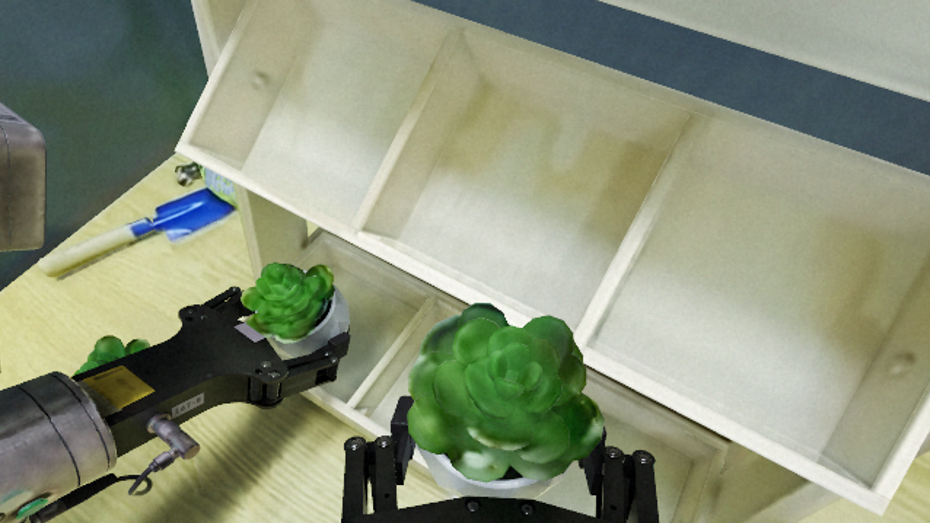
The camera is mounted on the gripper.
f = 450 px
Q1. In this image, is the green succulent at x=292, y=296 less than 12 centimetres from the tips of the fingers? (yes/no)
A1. No

